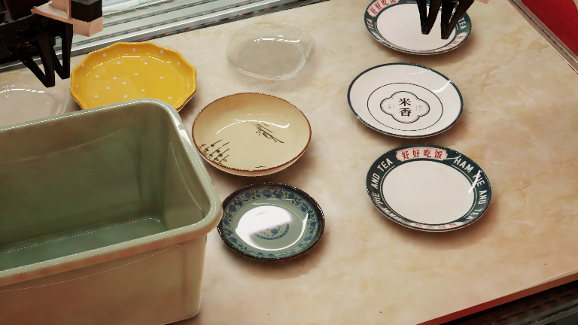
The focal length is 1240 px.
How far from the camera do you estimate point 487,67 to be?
6.583ft

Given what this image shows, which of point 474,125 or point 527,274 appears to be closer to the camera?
point 527,274

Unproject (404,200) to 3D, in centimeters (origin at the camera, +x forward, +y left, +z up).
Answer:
(176.2, -16.4, -5.4)

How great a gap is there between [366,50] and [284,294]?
21.69 inches

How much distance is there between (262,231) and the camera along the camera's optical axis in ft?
5.602

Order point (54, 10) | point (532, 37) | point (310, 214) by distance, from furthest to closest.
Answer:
point (532, 37) > point (310, 214) > point (54, 10)

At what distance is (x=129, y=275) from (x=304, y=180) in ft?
1.289

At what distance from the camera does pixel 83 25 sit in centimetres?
159.2

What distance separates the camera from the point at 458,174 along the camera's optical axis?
1.803m

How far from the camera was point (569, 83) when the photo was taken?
198.3cm

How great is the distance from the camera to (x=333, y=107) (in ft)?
6.285

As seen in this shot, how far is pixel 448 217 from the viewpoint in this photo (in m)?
1.740

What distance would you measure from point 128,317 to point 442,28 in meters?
0.657

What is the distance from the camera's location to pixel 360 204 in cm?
176.1

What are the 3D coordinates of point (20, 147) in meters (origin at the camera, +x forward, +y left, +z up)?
(1.581, 0.343, 0.019)

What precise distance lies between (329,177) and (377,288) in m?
0.220

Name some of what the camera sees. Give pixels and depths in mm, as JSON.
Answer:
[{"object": "cream plate", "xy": [272, 136], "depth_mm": 1850}, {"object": "white plate", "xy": [398, 113], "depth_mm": 1903}, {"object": "small blue patterned plate", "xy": [278, 214], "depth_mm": 1734}, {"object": "clear plate", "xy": [275, 58], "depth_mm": 1996}]
